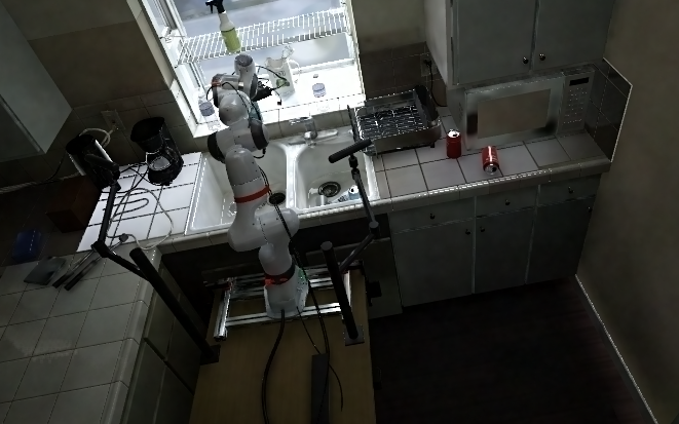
Is the spot at pixel (x=517, y=154) set back farther from the camera than the wire shelf near (x=314, y=20)?
A: No
B: Yes
Answer: A
Is the spot at pixel (x=648, y=168) set back farther from the camera than the cupboard door near (x=556, y=244)?
A: No
B: Yes
Answer: A
Is the spot at pixel (x=444, y=12) set back farther from the camera than the spot at pixel (x=367, y=107)?
A: Yes
B: No
Answer: B
Is the spot at pixel (x=373, y=47) set back farther from the camera than the spot at pixel (x=29, y=166)?
A: No
B: Yes
Answer: A
Estimate the camera's range to the spot at pixel (x=111, y=45).
A: 204cm
B: 413cm
Answer: A
Any idea how far the spot at pixel (x=373, y=47) is from the cupboard door near (x=556, y=244)?
A: 188cm
B: 278cm
C: 411cm
D: 128cm
Answer: D
